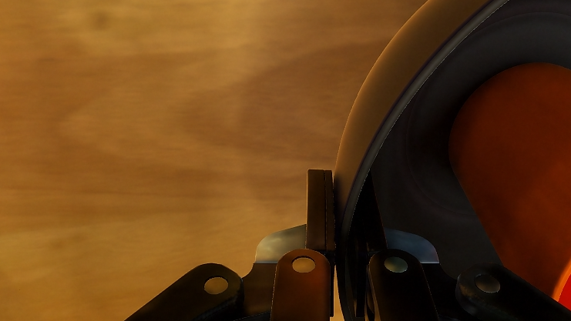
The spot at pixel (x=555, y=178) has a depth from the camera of 14.2 centimeters.
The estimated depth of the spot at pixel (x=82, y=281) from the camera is 26.3 centimeters.
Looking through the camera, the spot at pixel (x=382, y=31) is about 22.6 centimeters away.
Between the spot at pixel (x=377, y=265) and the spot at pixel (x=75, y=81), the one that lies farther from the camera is the spot at pixel (x=75, y=81).
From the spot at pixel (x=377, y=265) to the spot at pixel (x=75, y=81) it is 14.6 centimeters.
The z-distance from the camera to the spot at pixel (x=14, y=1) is 19.6 centimeters.
